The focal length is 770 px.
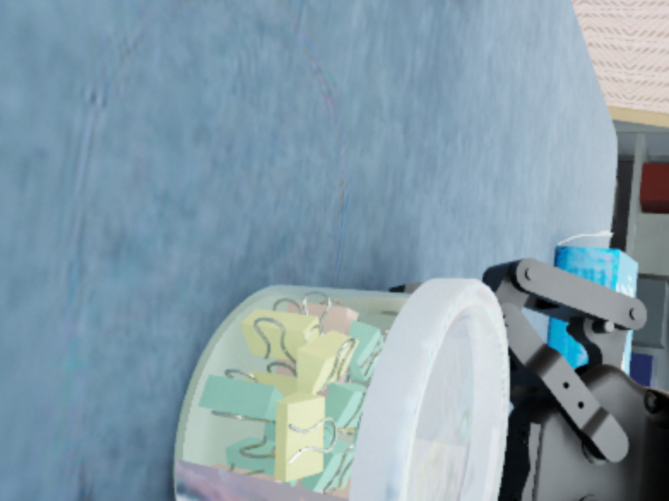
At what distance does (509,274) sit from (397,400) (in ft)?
0.362

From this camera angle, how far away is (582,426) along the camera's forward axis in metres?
0.261

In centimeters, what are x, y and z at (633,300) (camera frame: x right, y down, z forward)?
(11.3, 1.9, 28.2)

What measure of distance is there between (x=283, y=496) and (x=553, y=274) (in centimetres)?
13.5

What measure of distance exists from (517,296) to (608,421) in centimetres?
5.4

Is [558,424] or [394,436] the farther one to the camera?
[558,424]

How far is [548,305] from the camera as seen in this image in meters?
0.286

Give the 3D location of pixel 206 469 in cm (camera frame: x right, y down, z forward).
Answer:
(-3.2, 5.6, 19.8)

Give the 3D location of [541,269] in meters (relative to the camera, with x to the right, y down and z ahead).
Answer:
(0.075, 0.007, 0.271)

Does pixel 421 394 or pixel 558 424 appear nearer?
pixel 421 394

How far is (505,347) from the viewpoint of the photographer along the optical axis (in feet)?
0.810

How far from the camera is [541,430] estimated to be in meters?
0.263

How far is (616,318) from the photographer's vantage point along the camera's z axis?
278mm

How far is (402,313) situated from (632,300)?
0.130 m

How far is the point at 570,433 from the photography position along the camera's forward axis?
0.266 m

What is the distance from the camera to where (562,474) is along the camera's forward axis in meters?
0.263

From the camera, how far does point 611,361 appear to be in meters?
0.284

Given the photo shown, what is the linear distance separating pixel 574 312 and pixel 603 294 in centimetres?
1.3

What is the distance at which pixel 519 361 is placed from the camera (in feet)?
0.864

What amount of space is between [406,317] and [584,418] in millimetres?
107
